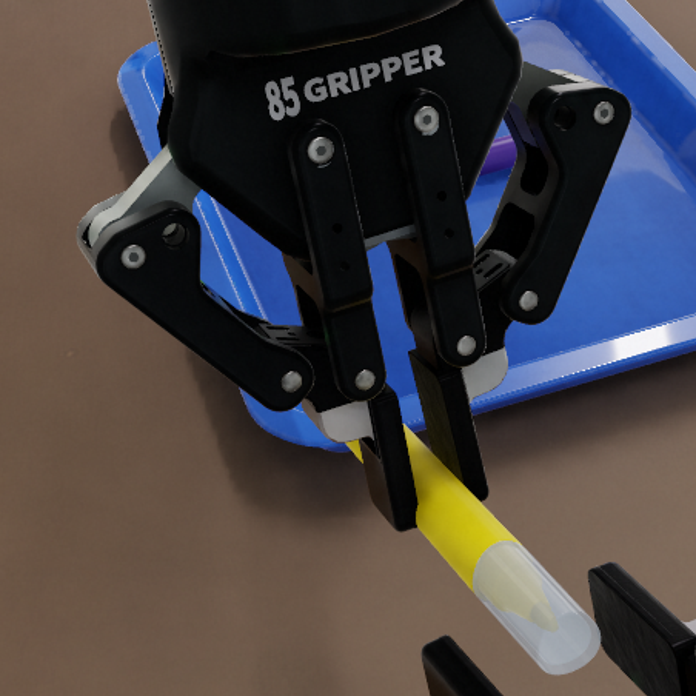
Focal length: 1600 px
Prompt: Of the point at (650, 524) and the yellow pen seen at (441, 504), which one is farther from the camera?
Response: the point at (650, 524)

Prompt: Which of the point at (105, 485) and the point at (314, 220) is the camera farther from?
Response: the point at (105, 485)

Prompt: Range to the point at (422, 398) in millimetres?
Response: 402mm

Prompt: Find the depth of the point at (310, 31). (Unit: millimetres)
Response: 318mm

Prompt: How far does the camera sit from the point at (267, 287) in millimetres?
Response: 716mm

